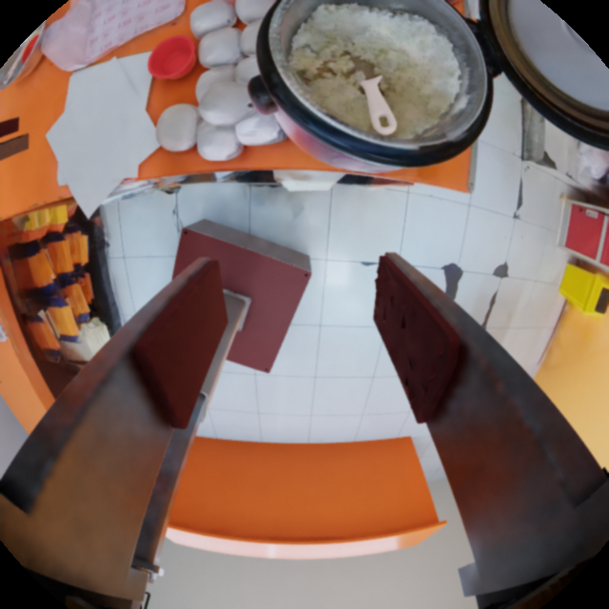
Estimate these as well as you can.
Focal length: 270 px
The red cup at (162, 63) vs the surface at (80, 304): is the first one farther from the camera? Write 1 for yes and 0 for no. 0
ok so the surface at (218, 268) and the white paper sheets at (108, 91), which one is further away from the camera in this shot white paper sheets at (108, 91)
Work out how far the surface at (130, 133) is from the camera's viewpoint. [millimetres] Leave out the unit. 353
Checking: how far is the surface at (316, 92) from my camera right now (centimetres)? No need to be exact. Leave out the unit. 22
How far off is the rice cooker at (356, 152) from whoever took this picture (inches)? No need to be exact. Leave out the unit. 9
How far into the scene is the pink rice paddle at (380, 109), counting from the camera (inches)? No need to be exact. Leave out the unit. 8
